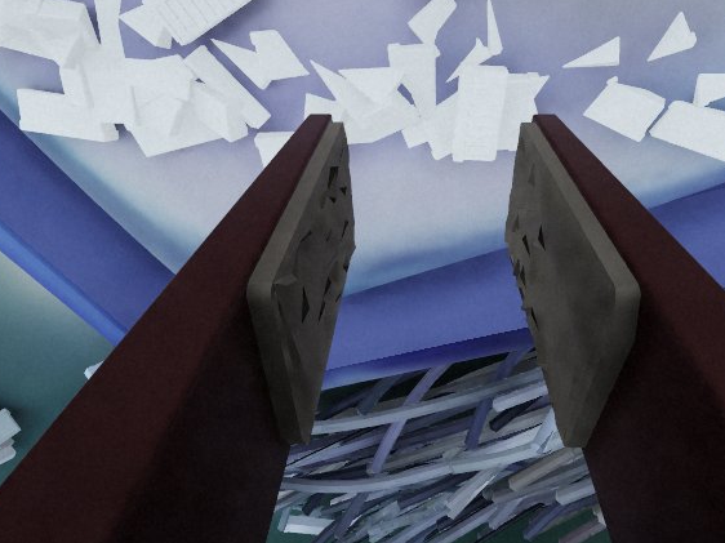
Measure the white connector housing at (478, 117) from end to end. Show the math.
Real size ≈ 2.0 cm
Edge pixels: (475, 159), (484, 66)
Apparent size = √((484 - 475)² + (159 - 66)²) = 93 px
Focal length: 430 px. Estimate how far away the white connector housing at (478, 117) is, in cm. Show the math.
Distance = focal length · real size / apparent size = 430 · 2.0 / 93 = 9.2 cm
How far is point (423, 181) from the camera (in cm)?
11.6
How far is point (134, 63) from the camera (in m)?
0.093
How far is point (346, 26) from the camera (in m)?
0.086
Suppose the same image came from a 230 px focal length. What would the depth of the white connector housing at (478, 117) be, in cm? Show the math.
Distance = focal length · real size / apparent size = 230 · 2.0 / 93 = 4.9 cm
